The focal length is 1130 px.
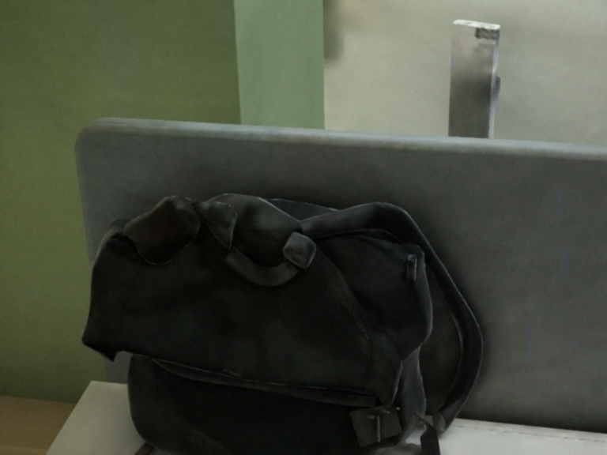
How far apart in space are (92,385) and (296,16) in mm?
1385

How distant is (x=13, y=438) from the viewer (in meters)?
2.66

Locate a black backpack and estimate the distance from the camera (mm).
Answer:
(212, 368), 1327 mm

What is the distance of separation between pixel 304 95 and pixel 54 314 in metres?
0.85

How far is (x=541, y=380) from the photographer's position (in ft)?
4.87

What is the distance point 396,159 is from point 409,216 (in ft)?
0.26

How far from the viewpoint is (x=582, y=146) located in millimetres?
1333

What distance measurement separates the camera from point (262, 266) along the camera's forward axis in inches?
51.05

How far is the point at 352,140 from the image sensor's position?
1376 mm

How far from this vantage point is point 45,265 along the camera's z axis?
8.500 ft

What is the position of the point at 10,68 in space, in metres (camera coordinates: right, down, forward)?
(-0.616, -0.335, 2.369)

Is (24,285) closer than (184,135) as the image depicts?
No

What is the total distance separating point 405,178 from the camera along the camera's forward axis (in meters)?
1.39

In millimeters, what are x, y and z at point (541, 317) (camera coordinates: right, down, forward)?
(305, 115, 1439)

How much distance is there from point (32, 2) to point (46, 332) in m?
0.81

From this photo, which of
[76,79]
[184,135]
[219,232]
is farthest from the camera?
[76,79]

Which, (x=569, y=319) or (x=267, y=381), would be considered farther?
(x=569, y=319)

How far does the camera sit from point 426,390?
152.9 centimetres
